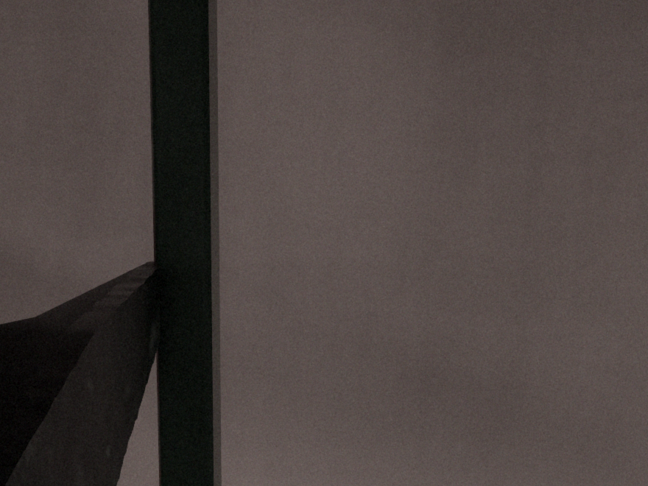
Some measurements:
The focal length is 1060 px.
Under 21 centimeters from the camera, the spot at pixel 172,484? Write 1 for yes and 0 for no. 1
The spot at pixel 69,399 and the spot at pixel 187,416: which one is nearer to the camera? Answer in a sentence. The nearer to the camera, of the spot at pixel 69,399 and the spot at pixel 187,416, is the spot at pixel 69,399.
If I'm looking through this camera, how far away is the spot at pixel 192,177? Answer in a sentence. The range from the camera to the spot at pixel 192,177 is 12.5 centimeters.
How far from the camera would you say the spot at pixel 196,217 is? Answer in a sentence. The distance between the lens and the spot at pixel 196,217 is 12.6 centimeters.
